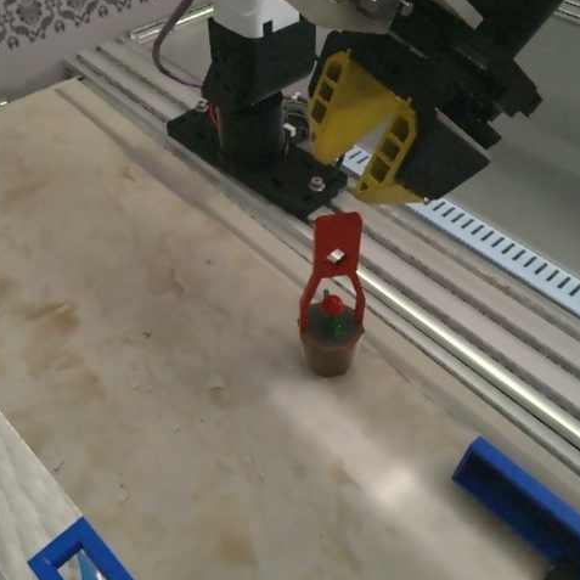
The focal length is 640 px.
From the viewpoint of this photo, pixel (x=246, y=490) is 399 millimeters away.
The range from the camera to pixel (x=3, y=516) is 151 millimeters.
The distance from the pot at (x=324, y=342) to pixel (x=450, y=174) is 155 millimeters.
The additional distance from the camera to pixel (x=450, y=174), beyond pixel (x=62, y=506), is 168 millimeters.
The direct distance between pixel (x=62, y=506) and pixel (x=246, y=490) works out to 259 millimeters.
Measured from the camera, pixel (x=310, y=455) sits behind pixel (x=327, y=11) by 156 millimeters.
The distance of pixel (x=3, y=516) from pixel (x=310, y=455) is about 281 millimeters.
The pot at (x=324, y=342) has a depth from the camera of 430 millimeters.
